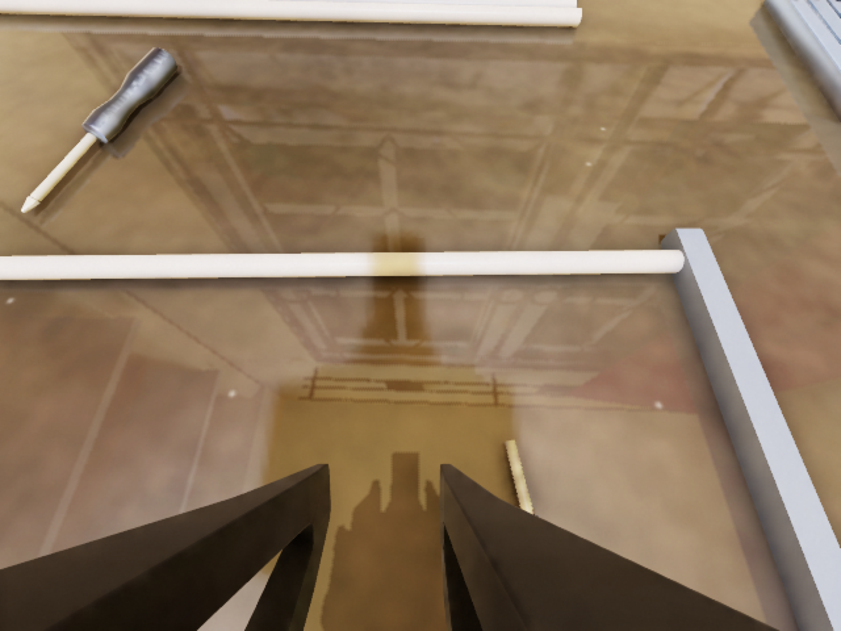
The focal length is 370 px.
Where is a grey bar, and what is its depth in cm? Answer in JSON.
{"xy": [731, 377], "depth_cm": 16.2}
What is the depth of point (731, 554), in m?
0.144
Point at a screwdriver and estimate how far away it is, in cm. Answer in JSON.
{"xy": [107, 120], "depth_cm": 23.2}
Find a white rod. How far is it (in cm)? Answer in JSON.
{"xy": [624, 259], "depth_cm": 18.9}
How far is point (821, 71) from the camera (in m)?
0.270
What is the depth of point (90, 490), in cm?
15.0
